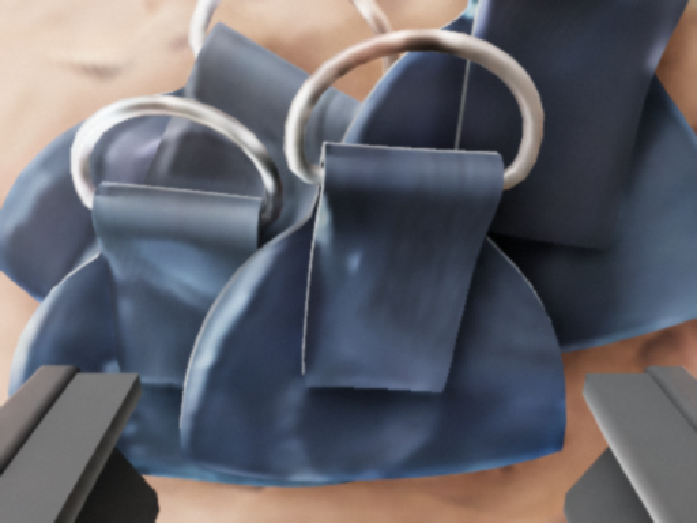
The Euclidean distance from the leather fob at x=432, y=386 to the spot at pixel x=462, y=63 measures 4 cm.
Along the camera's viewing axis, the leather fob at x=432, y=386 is 8 cm out.
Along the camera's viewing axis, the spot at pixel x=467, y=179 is 6 cm out.
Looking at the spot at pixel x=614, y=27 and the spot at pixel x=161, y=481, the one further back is the spot at pixel x=161, y=481.
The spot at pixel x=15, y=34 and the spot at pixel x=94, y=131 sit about 2 cm from each other.
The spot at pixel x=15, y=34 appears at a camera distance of 8 cm.
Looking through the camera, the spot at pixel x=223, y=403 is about 8 cm away.
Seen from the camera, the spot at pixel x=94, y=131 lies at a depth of 7 cm.
